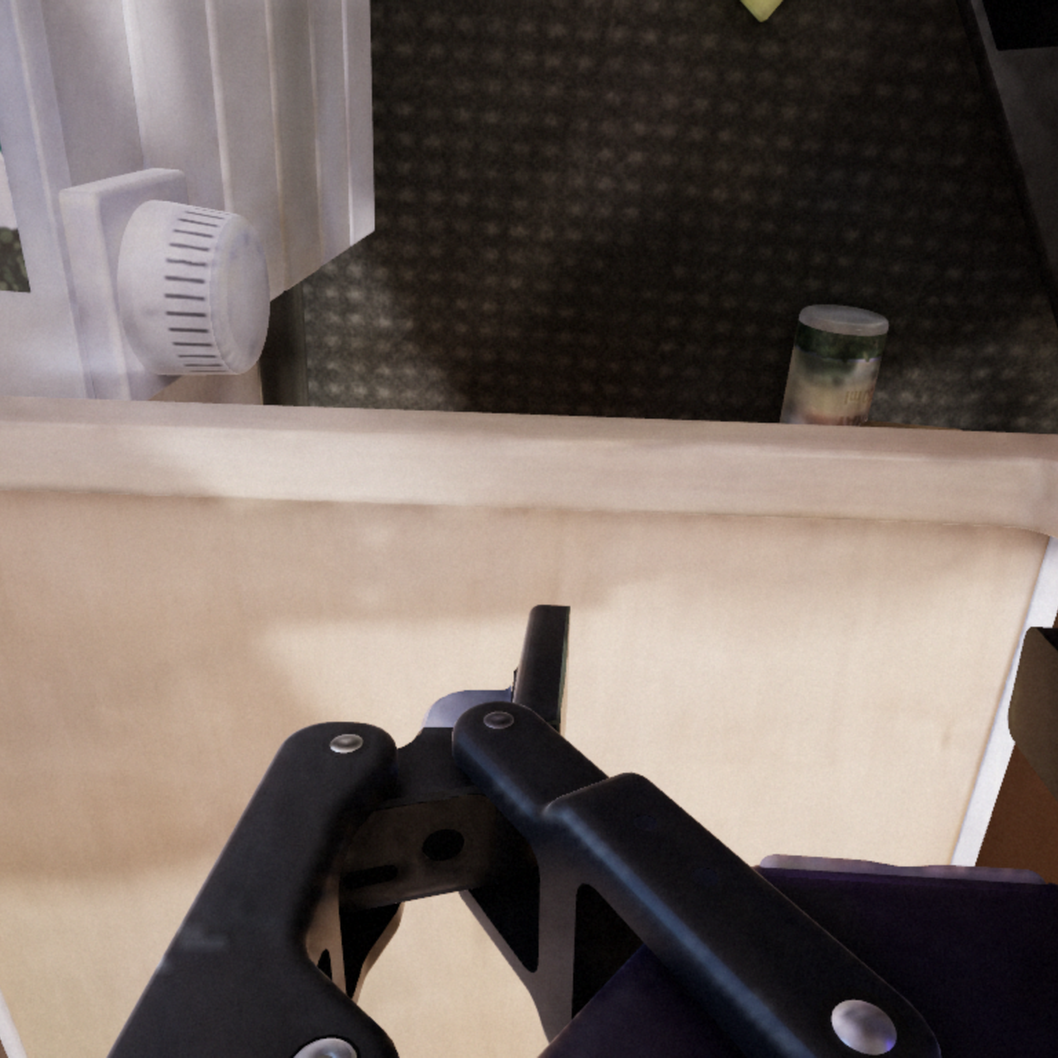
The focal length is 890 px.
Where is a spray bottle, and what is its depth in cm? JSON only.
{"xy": [842, 347], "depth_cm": 83.6}
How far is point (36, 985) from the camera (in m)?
0.330
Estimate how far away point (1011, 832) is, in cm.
51.3
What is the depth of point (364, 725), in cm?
11.2
